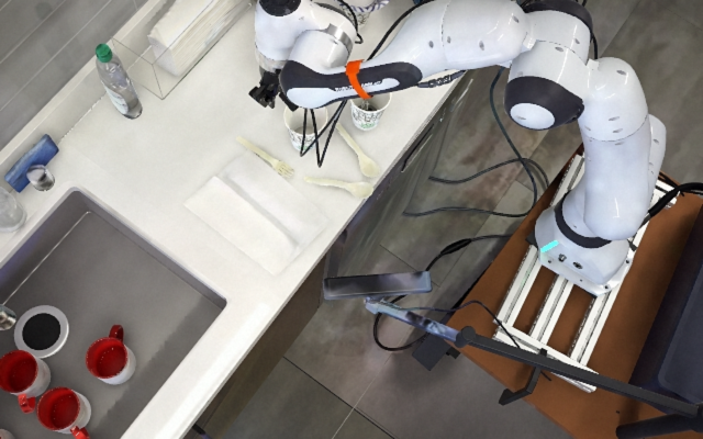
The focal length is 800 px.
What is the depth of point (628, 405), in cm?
170.8
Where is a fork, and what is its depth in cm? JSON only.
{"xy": [278, 166], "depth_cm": 169.6}
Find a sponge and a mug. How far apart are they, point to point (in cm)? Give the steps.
Sponge: pixel (20, 179), depth ~ 160.7 cm
Mug: pixel (18, 364), depth ~ 166.7 cm
Gap in the image plane ~ 38.3 cm
Depth gap = 166.7 - 160.7 = 6.0 cm
Total distance = sqrt(gap in the image plane**2 + depth gap**2) = sqrt(38.3**2 + 6.0**2) = 38.8 cm
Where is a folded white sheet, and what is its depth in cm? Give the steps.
Position in the image: (256, 224)
Edges: (215, 175), (302, 250)
Span in the image = sqrt((302 - 215)**2 + (250 - 175)**2) = 115 px
Physical span ~ 24.2 cm
Depth = focal length * physical span / span in the image = 800 * 24.2 / 115 = 168.3 cm
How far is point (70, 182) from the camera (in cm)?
165.4
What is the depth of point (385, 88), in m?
1.308
